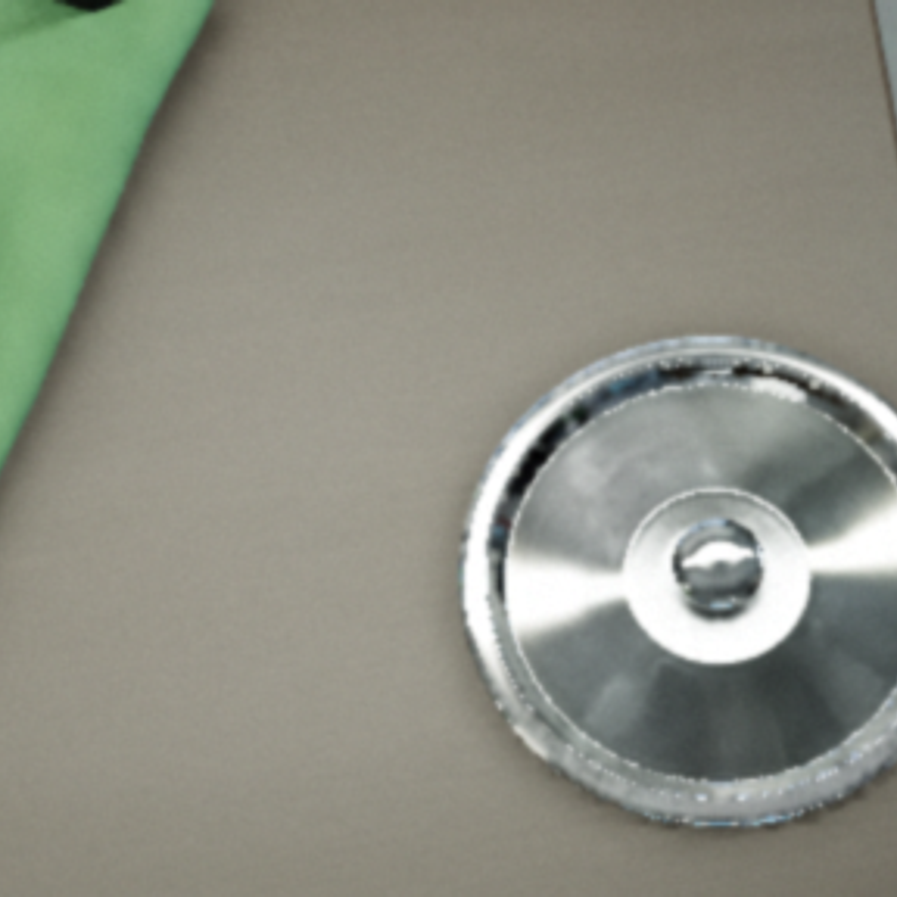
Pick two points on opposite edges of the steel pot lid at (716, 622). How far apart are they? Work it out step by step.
True size ≈ 9.9 cm
Edge pixels: (716, 336), (716, 827)
Apparent size = 827 − 336 = 491 px
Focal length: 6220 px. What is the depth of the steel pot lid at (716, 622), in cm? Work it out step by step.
Depth = focal length × true size ÷ apparent size = 6220 × 9.9 ÷ 491 = 125.4 cm
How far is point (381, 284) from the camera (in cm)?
121.6
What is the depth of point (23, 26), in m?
1.234
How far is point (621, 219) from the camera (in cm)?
121.9
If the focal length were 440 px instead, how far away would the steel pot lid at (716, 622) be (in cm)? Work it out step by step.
Depth = focal length × true size ÷ apparent size = 440 × 9.9 ÷ 491 = 8.9 cm
